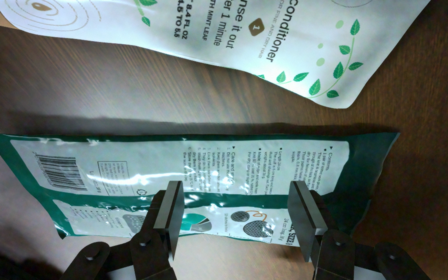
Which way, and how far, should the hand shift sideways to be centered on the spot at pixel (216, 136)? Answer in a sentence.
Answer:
Relative to the jaws, the side-to-side position of the spot at pixel (216, 136) is 12 millimetres to the left.
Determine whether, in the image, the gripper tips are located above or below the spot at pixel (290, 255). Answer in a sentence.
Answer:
In the image, the gripper tips are above the spot at pixel (290, 255).
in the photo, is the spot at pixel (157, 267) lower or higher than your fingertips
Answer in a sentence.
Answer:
In the photo, the spot at pixel (157, 267) appears lower than the fingertips.
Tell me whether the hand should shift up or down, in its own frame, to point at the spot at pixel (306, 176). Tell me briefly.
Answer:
Shift down.
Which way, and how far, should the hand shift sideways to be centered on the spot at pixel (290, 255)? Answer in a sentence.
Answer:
Relative to the jaws, the side-to-side position of the spot at pixel (290, 255) is 71 millimetres to the right.
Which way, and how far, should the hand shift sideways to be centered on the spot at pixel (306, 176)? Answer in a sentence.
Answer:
Relative to the jaws, the side-to-side position of the spot at pixel (306, 176) is 55 millimetres to the right.
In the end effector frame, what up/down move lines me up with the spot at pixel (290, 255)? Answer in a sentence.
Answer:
Relative to where the jaws point in the wrist view, the spot at pixel (290, 255) is 160 millimetres down.
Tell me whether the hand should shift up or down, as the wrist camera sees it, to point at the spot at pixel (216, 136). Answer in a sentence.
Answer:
For pointing at the spot at pixel (216, 136), the required shift in the wrist image is up.
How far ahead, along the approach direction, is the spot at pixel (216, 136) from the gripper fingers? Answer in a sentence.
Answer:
Projected onto the approach axis, the distance from the fingertips to the spot at pixel (216, 136) comes to 46 millimetres.
